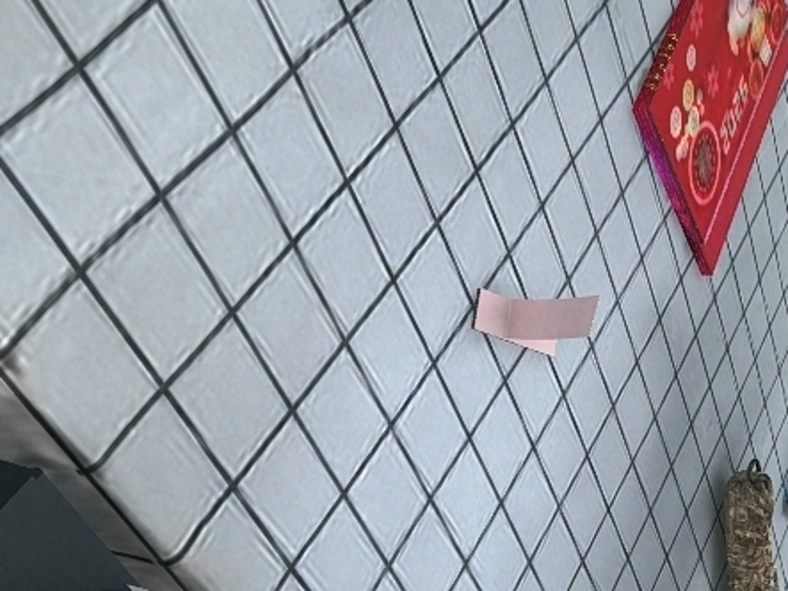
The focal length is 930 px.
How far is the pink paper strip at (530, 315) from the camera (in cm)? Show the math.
Actual span ≈ 5.2 cm
Edges: (476, 312), (593, 319)
Apparent span = √((593 - 476)² + (319 - 312)²) = 117 px
Distance from the camera = focal length · actual span / apparent span = 930 · 5.2 / 117 = 41.3 cm
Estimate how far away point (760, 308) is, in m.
0.698
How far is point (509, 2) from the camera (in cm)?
42.1
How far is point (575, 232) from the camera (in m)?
0.483
